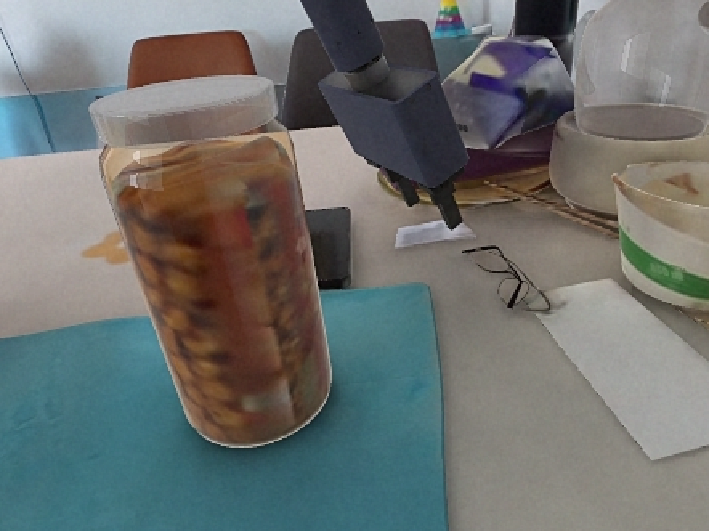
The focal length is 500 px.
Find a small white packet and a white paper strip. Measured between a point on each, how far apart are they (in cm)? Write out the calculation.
Small white packet: at (403, 235), depth ≈ 55.1 cm
White paper strip: at (656, 403), depth ≈ 31.8 cm
Difference across the image ≈ 19.0 cm
Depth difference = 55.1 - 31.8 = 23.3 cm
Total distance = √(difference across the image² + depth difference²) = √(19.0² + 23.3²) = 30.1 cm
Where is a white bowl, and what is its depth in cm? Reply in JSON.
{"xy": [664, 230], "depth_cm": 37.4}
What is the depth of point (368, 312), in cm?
42.7
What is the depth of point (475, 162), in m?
0.604
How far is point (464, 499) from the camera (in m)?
0.273
